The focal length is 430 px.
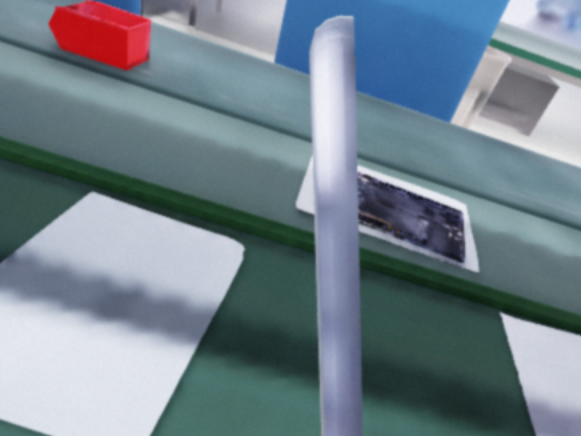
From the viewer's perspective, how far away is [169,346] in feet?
1.26

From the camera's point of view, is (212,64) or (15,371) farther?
(212,64)

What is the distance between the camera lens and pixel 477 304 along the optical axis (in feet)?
1.78

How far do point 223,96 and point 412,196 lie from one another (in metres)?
0.42

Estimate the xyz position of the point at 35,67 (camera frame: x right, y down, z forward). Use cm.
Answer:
(-41.9, -24.3, 79.2)

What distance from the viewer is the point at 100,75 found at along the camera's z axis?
2.733 feet

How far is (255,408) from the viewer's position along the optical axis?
35.3cm

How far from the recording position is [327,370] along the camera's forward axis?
0.199 ft

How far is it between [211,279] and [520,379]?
35.6cm

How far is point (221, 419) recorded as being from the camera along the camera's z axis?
13.37 inches

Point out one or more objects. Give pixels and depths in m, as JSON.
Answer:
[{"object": "black housing", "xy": [395, 210], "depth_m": 0.687}, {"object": "red parts bin", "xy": [77, 22], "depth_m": 0.837}, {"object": "white rectangular sheet", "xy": [473, 263], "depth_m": 0.615}]

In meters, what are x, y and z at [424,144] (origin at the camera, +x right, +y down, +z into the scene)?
(0.302, -0.157, 0.964)

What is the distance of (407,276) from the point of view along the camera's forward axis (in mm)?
543

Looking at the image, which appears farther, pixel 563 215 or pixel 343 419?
pixel 563 215

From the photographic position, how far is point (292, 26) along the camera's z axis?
4.142ft

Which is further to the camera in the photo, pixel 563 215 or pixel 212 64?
pixel 212 64

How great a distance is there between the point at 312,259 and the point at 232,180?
0.19 meters

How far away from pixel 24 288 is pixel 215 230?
8.15 inches
